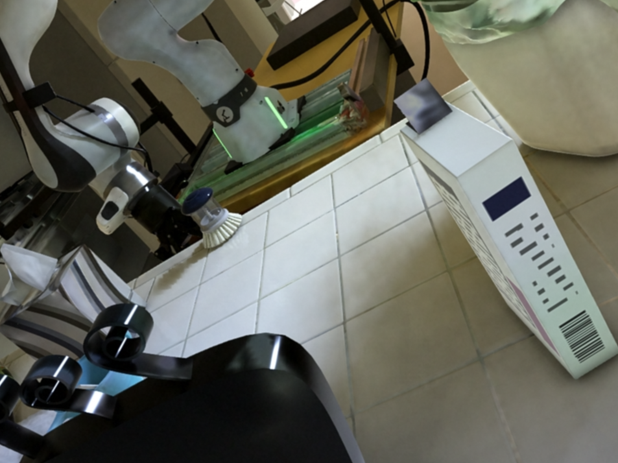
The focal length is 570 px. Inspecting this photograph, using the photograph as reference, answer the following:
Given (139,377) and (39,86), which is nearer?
(139,377)

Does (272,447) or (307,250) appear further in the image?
(307,250)

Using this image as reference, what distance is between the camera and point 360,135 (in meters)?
1.071

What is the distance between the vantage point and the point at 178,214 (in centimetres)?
99.3

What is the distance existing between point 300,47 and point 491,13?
144.4 cm

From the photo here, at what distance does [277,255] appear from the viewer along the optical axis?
0.738 meters

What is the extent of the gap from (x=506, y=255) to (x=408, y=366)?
0.179 m

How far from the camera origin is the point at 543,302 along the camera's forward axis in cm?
33.1

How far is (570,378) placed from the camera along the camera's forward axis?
370 mm

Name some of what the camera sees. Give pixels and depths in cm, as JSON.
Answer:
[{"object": "small opened carton", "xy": [522, 220], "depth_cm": 30.4}]

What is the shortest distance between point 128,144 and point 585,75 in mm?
705

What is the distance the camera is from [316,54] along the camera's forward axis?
1.708 m

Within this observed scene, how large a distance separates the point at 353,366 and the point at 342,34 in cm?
139.4

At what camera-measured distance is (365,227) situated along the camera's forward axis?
661mm

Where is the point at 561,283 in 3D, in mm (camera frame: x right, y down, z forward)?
(146, 30, 327)

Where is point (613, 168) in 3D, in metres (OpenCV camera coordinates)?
(0.265, -0.054, 0.494)

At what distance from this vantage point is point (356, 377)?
1.593 feet

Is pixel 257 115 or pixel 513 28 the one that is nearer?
pixel 513 28
